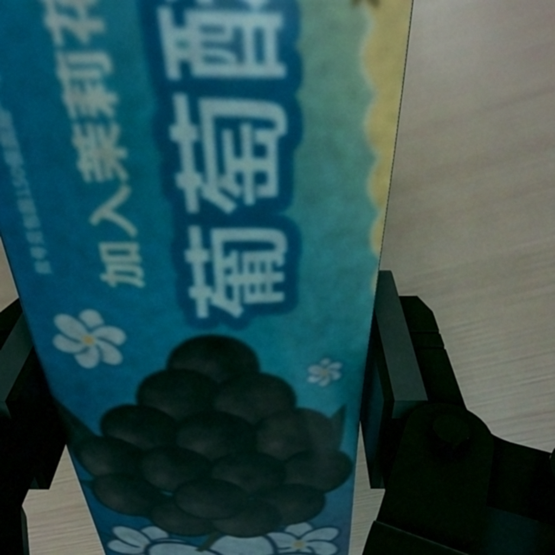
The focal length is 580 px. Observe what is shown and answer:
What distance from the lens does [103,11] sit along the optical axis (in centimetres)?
6.1

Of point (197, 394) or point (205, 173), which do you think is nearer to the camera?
point (205, 173)

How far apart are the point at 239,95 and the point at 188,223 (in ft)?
0.06

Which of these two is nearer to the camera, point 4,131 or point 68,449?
point 4,131

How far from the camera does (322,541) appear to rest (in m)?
0.13

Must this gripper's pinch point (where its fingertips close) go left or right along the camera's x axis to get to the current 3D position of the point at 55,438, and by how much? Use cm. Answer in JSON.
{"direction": "left", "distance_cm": 2.8}

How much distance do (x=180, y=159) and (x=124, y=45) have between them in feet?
0.05

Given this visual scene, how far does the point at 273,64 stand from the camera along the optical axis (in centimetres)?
6.7

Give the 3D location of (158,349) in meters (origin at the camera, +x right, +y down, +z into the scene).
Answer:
(-0.018, 0.011, 0.090)

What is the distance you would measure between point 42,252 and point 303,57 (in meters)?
0.04

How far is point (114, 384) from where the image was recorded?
9.6 cm

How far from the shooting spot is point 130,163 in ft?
0.24

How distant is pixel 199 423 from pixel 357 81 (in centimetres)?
6.2

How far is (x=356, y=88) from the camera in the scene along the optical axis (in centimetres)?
7.0

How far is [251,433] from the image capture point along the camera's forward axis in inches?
4.03

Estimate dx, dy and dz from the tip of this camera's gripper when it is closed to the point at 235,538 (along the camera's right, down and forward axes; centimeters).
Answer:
(0.3, 4.8, 0.2)

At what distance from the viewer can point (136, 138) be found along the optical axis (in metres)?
0.07

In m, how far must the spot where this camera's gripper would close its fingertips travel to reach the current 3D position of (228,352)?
0.03

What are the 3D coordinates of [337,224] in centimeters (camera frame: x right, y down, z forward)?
(0.8, -0.7, 8.0)

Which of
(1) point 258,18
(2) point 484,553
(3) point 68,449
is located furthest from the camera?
(3) point 68,449

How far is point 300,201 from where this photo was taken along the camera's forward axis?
77mm

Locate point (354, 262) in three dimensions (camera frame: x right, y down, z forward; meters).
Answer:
(0.011, -0.002, 0.084)

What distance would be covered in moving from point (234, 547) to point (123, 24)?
107 millimetres

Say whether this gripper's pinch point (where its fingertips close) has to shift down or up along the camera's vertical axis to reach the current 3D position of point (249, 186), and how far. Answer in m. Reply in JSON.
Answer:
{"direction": "up", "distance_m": 0.019}

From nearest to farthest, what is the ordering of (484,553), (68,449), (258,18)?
1. (258,18)
2. (484,553)
3. (68,449)

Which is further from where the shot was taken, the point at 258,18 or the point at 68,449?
the point at 68,449

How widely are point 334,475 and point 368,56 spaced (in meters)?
0.08
